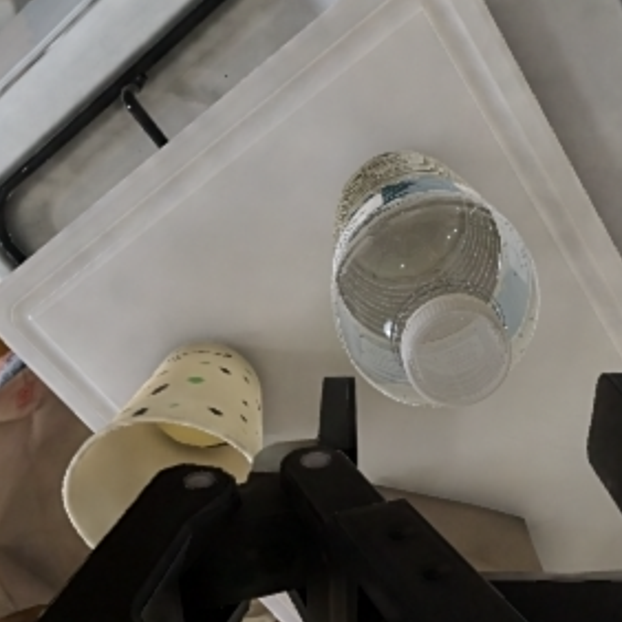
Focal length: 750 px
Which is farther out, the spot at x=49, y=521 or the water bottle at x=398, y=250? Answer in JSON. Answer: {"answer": "spot at x=49, y=521"}
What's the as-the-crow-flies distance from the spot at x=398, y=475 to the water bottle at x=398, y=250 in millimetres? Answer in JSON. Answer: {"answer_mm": 245}
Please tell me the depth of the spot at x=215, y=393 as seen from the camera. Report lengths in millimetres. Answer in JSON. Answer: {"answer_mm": 341}
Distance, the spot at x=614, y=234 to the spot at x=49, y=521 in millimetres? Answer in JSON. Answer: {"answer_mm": 473}
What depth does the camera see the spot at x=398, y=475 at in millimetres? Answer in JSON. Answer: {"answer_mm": 432}
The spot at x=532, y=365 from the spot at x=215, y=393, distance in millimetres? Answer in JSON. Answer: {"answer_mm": 177}
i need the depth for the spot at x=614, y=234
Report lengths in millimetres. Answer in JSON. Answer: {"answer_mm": 426}
